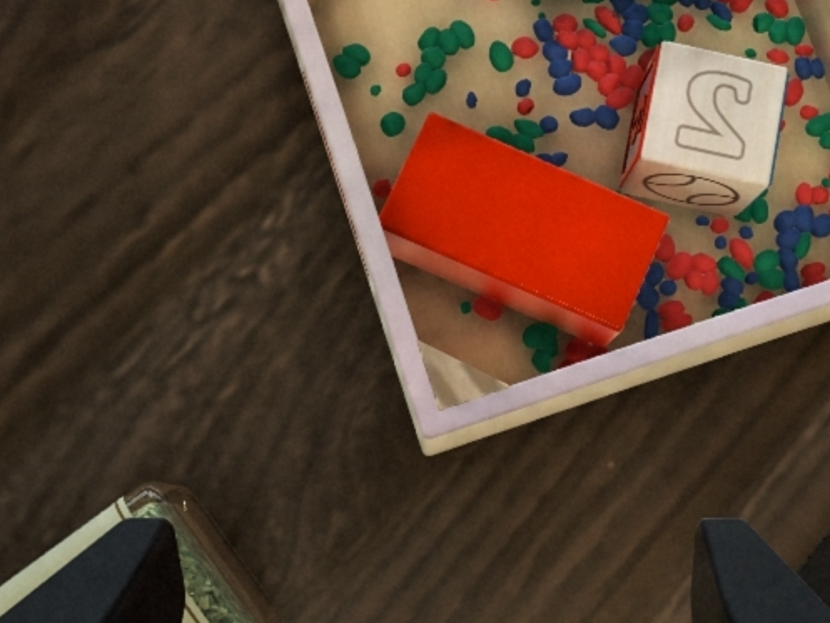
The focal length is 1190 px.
<question>Please determine how far apart the loose beads at pixel <633, 17> and the block at pixel <735, 117> are.
(A) 2.6 cm (B) 4.8 cm (C) 0.8 cm (D) 1.5 cm</question>
<answer>(B)</answer>
<question>How long does the red block at pixel <465, 191> measure from end to end?
(A) 11.0 cm (B) 3.1 cm (C) 5.9 cm</question>
<answer>(C)</answer>
